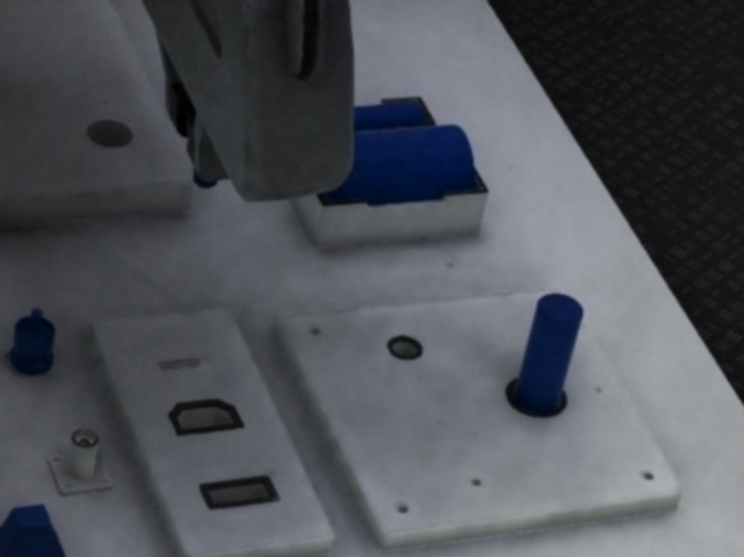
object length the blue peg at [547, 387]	4.4 centimetres
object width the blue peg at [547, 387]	1.6 centimetres
